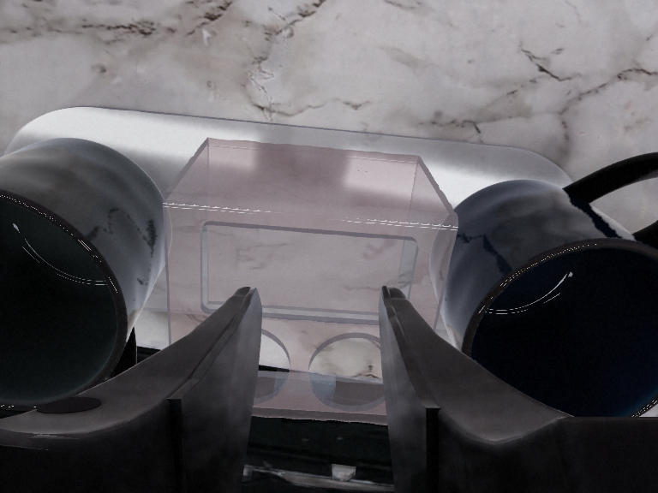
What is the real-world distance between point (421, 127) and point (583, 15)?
3.35 inches

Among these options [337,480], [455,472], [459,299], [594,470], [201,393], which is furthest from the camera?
[337,480]

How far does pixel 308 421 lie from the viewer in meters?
0.329

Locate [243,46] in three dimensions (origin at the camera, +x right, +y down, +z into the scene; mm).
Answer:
(-38, -90, 239)

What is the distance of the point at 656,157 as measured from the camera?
207 mm

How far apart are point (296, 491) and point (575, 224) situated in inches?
10.19

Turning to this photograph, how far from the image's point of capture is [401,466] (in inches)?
4.23

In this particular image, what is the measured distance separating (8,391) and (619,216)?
0.970 ft

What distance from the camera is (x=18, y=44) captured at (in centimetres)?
23.6

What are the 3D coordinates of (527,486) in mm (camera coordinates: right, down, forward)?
(15, 18, 39)

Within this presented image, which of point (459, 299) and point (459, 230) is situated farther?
point (459, 230)

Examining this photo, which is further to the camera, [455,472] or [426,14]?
[426,14]

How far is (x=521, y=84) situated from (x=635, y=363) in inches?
5.28

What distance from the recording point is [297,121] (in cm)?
25.3

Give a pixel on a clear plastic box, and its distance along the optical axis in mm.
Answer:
(308,237), 268 mm

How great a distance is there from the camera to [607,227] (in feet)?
0.638

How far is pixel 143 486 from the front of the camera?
68 mm

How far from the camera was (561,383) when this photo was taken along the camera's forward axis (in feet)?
0.792
